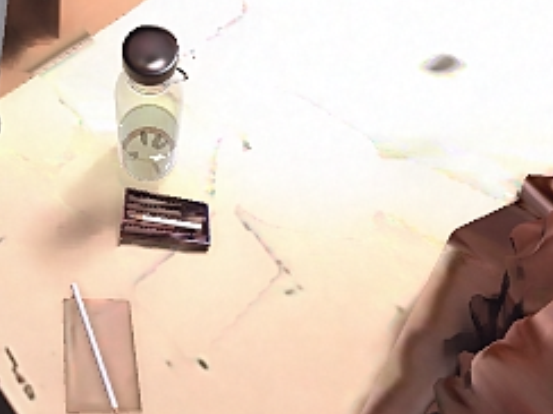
depth of the clear bottle near x=141, y=157
[inches] Tell me briefly.
The clear bottle near x=141, y=157 sits 33.0 inches from the camera.
How far does the camera sit from the thin pinkish rectangular sheet near x=116, y=356 in inches? Use a full sentence.
From the lens, the thin pinkish rectangular sheet near x=116, y=356 is about 33.5 inches away.
what's the real distance the clear bottle near x=141, y=157 to the thin pinkish rectangular sheet near x=116, y=356
[inches] Use a full sentence.
The estimated distance from the thin pinkish rectangular sheet near x=116, y=356 to the clear bottle near x=141, y=157 is 9.4 inches.
Range to the dark round bottle cap near x=162, y=48 in inches? Use a full sentence.
The scene depth at the dark round bottle cap near x=162, y=48 is 27.2 inches.
Would the surface at x=472, y=175 be farther from the viewpoint than the surface at x=118, y=317? Reply YES or NO.
YES
Based on this photo, what's the distance between the surface at x=270, y=227 and the dark round bottle cap near x=162, y=48 in inches? Use a full sentence.
Measured in 3D, the distance from the surface at x=270, y=227 to the dark round bottle cap near x=162, y=48 is 12.4 inches.
how far between the surface at x=118, y=317 and the surface at x=472, y=175
[inches] Reply in plain English.
Straight-line distance, the surface at x=118, y=317 to the surface at x=472, y=175: 18.7 inches.
Measure how far the surface at x=245, y=202 and the surface at x=103, y=256 are from each other. [inches] Use a full sentence.
The distance from the surface at x=245, y=202 to the surface at x=103, y=256 is 7.5 inches.
